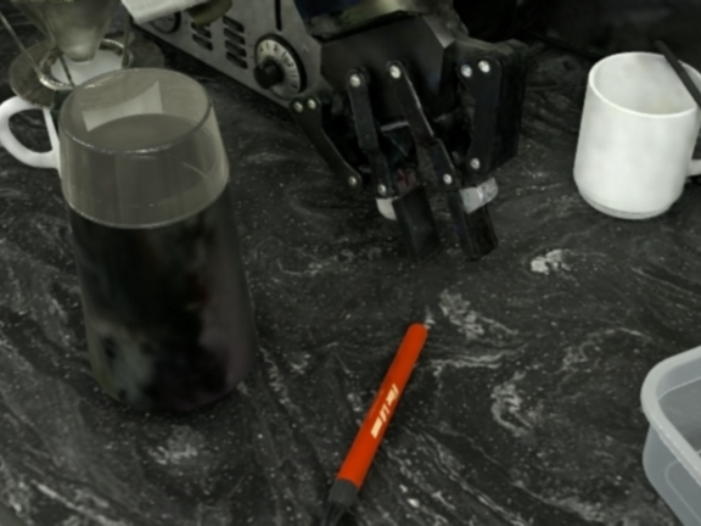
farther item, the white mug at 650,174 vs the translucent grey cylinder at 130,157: white mug
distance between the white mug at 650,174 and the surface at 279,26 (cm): 28.0
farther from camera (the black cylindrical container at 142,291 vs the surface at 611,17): surface at 611,17
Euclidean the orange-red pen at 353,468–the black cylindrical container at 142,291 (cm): 14.3
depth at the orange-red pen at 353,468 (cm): 55.5
